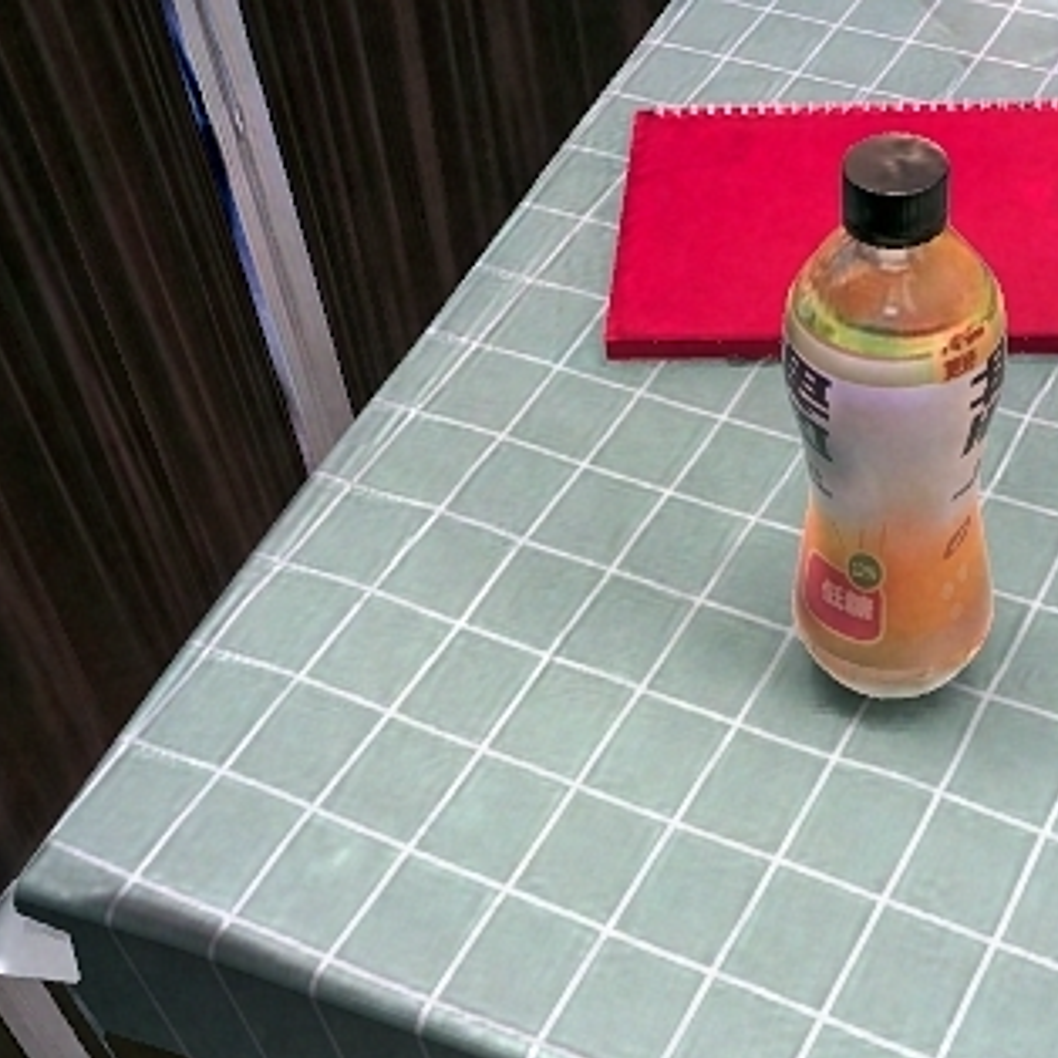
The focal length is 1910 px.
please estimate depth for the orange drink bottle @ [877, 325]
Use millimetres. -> 544 millimeters
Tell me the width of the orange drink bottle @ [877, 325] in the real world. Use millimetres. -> 55 millimeters
